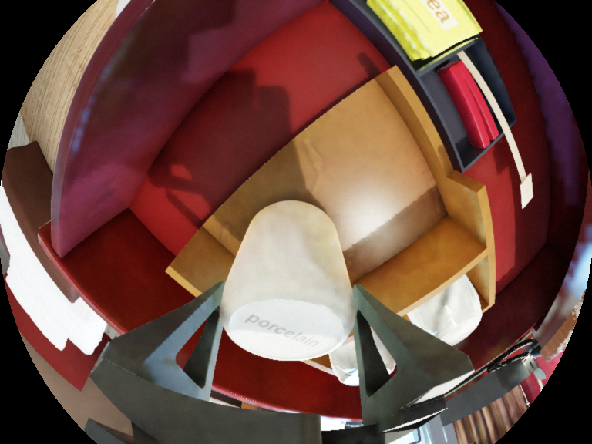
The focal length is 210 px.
[INFO] estimated depth of the red sachets near [465, 105]: 10.3 cm
[INFO] estimated depth of the white mug near [272, 313]: 8.7 cm
[INFO] estimated depth of the flat off-white strip near [524, 186]: 10.8 cm
[INFO] estimated depth of the spot at [174, 109]: 11.3 cm
